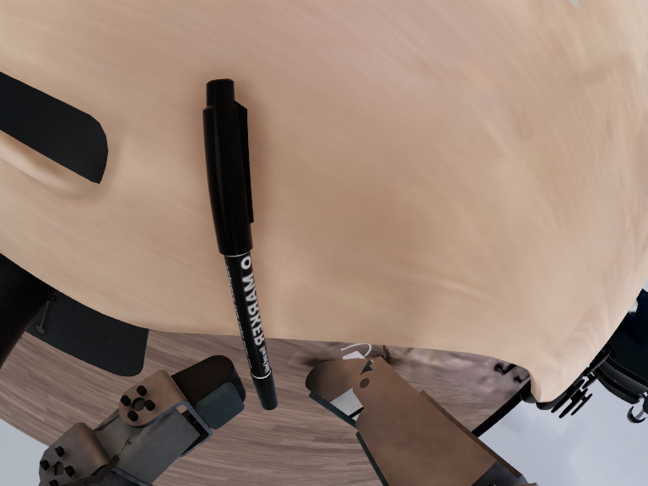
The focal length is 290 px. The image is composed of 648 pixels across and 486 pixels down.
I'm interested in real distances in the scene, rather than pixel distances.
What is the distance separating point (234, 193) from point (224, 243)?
0.052ft

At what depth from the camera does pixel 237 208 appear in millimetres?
78

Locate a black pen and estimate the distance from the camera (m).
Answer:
(231, 215), 0.078 m

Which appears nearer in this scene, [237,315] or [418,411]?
[418,411]

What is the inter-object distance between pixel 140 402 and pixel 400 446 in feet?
0.303

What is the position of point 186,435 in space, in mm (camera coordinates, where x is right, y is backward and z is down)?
(-56, -88, 78)

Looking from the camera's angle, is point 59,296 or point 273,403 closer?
point 273,403

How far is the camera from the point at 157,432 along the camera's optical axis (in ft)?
0.246

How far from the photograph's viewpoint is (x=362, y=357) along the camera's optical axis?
1251 millimetres

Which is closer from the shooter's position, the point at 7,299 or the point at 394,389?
the point at 394,389

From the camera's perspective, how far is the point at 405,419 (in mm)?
64

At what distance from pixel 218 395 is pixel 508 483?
0.100m

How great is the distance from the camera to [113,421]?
0.072 metres

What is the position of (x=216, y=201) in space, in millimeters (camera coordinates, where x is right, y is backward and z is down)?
(-30, -76, -12)

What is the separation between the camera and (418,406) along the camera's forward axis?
65 millimetres

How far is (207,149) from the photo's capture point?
0.229ft

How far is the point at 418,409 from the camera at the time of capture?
0.209ft

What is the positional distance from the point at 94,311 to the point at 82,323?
67 mm
